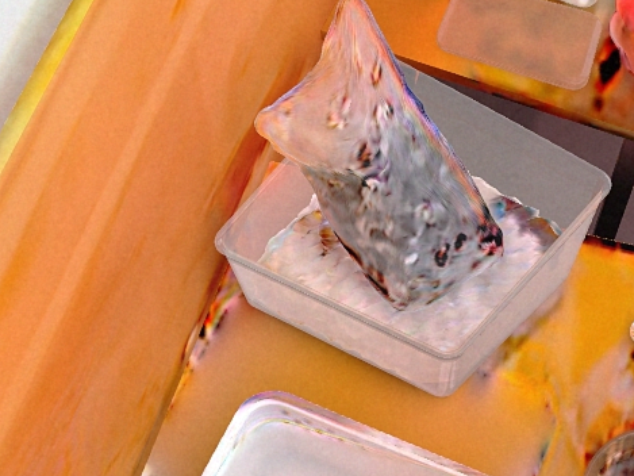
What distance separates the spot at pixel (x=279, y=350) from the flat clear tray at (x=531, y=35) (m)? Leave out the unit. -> 0.49
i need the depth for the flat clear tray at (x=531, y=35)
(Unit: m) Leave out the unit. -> 1.55
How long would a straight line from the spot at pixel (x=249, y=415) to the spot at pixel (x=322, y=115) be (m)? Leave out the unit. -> 0.30
